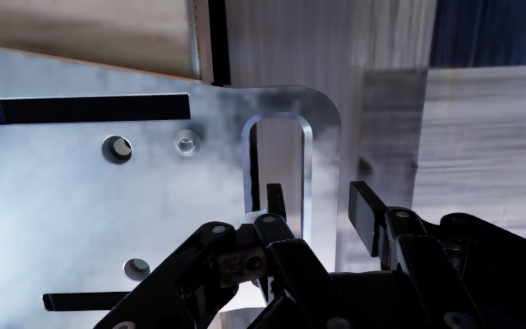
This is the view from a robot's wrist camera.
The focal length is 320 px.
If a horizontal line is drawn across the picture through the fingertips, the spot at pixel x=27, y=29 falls above it.
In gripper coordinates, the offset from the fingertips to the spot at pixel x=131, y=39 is 9.4cm left, 7.9cm up and 2.3cm forward.
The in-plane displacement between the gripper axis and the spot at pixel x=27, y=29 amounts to 14.7cm left and 8.4cm up.
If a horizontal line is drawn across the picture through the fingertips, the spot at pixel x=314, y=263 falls below it.
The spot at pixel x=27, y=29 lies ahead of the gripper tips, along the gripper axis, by 2.4cm.
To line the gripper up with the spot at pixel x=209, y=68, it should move 5.9cm left and 6.4cm up.
